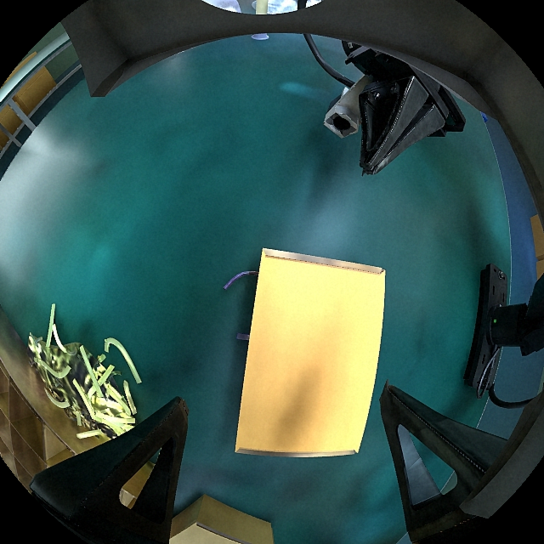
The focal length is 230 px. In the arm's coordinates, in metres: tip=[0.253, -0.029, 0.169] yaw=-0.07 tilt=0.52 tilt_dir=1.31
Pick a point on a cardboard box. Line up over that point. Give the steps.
Cardboard box: at (291, 356)
Where the gripper would land: (272, 370)
Offset right in the image: about 0.015 m
Offset up in the image: about 0.010 m
Image right, in the arm's axes = (cos(yaw), sin(yaw)) = (cos(-0.07), sin(-0.07)) = (0.998, -0.070)
Image up, in the arm's axes = (-sin(yaw), cos(yaw)) = (0.070, 0.998)
Move = offset right * image right + offset up * image up = 0.015 * (0.998, -0.070) + 0.010 * (0.070, 0.998) = (0.016, 0.009) m
New position = tip + move = (0.253, -0.029) + (0.016, 0.009) = (0.269, -0.020) m
Length of the move = sqrt(0.016^2 + 0.009^2) = 0.018 m
Already lined up (within 0.02 m)? 0.018 < 0.02, so yes
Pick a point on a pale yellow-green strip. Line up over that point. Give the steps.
Pale yellow-green strip: at (122, 350)
Where the gripper would land: (272, 370)
Offset right in the image: about -0.164 m
Offset up in the image: about 0.000 m
Image right, in the arm's axes = (cos(yaw), sin(yaw)) = (cos(-0.07), sin(-0.07)) = (0.998, -0.070)
Image up, in the arm's axes = (-sin(yaw), cos(yaw)) = (0.070, 0.998)
Move = offset right * image right + offset up * image up = -0.164 * (0.998, -0.070) + 0.000 * (0.070, 0.998) = (-0.164, 0.011) m
New position = tip + move = (0.253, -0.029) + (-0.164, 0.011) = (0.089, -0.018) m
Length of the move = sqrt((-0.164)^2 + 0.011^2) = 0.164 m
Already lined up (within 0.02 m)? 0.164 >= 0.02, so no
